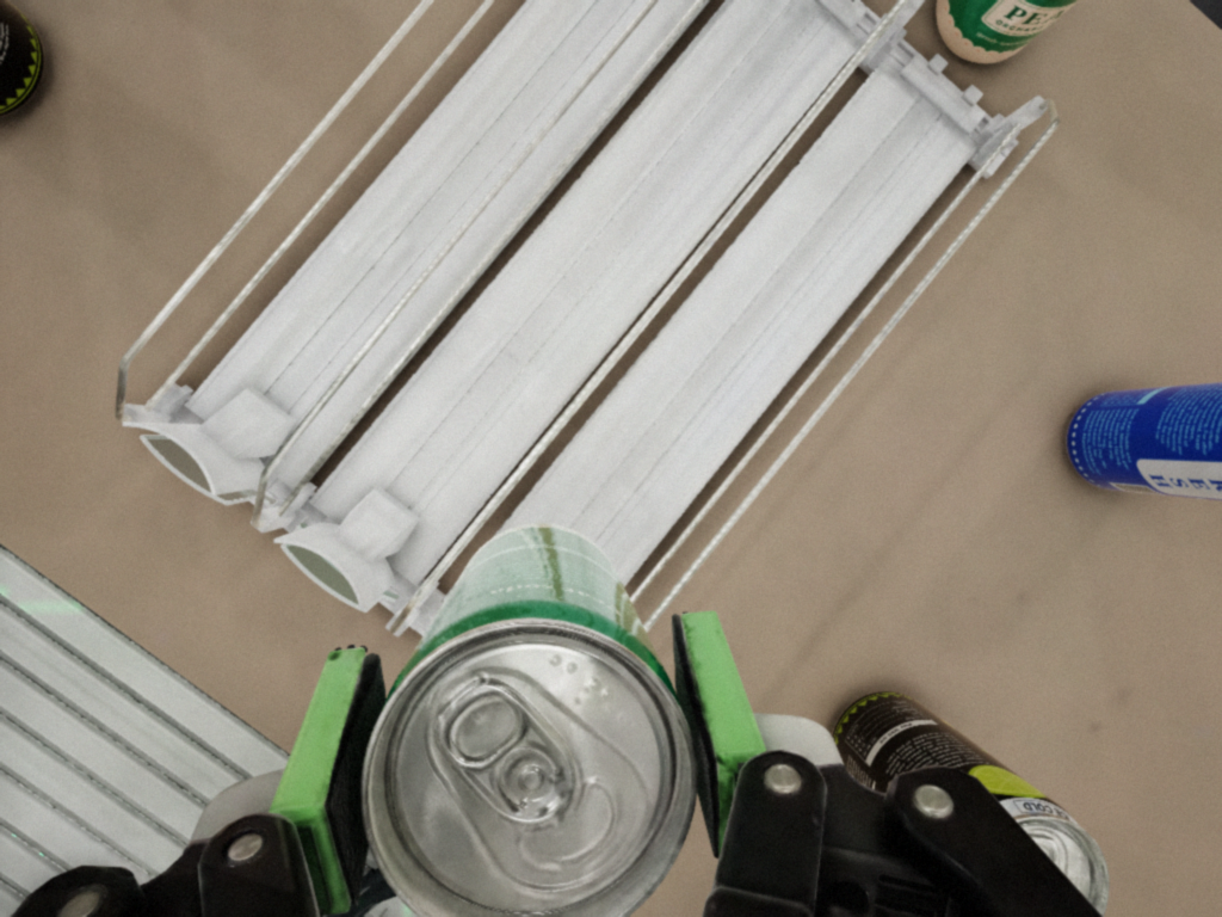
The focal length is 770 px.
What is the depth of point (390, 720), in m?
0.119
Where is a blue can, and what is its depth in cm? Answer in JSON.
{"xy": [1127, 444], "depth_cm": 36.1}
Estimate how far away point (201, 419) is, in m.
0.371
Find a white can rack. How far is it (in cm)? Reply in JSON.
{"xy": [235, 412], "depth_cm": 35.2}
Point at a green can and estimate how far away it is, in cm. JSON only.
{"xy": [574, 706], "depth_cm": 12.1}
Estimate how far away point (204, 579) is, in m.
0.381
